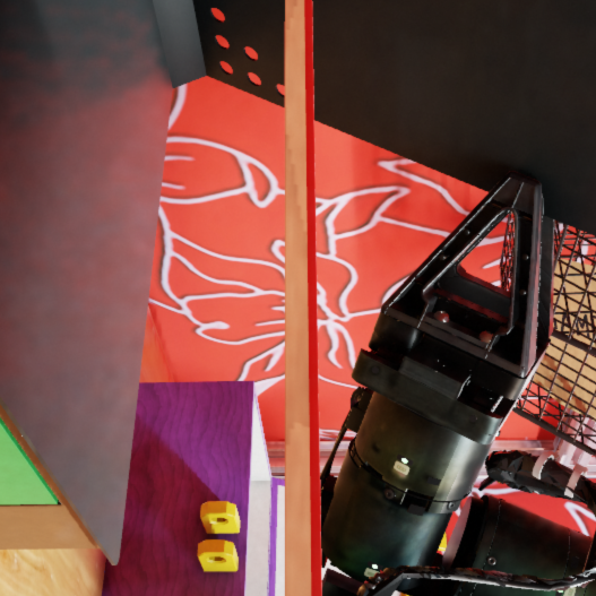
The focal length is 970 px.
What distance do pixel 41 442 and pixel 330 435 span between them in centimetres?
79.5

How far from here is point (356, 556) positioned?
45.4 cm

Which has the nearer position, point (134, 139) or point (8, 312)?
point (8, 312)

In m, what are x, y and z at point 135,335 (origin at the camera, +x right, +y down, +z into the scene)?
(-0.063, 0.014, 0.375)

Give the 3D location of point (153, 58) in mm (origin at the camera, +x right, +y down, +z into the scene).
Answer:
(-63, -105, 421)

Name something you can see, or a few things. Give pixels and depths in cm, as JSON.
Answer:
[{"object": "thin flat board", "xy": [304, 312], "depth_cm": 10.3}]

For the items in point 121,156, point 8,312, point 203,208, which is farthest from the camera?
point 203,208

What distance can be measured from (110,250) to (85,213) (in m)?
0.033

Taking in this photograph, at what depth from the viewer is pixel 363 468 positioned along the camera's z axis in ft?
1.468

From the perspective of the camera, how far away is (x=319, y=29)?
15.80 inches

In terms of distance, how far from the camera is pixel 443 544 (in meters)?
0.877

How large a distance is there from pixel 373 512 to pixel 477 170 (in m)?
0.162

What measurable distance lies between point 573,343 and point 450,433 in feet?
0.505

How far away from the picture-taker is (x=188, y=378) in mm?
923

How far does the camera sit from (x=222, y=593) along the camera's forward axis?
1.980 feet

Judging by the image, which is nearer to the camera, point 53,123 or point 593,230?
point 53,123

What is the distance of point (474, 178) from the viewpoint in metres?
0.420

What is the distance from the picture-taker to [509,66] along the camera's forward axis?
0.359m
